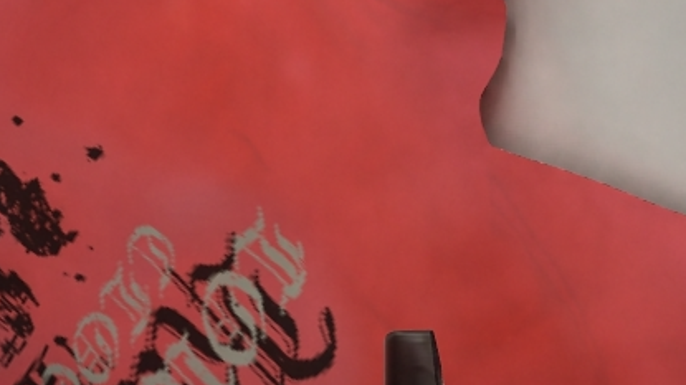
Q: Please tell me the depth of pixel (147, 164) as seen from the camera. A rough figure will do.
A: Roughly 38 cm
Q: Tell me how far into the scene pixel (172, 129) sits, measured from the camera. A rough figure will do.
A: Roughly 38 cm
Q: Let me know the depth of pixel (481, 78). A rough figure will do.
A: Roughly 36 cm
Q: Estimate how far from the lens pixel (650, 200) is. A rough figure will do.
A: Roughly 37 cm
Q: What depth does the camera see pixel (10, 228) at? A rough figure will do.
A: Roughly 40 cm
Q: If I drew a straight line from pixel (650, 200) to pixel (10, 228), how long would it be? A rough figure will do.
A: Roughly 22 cm
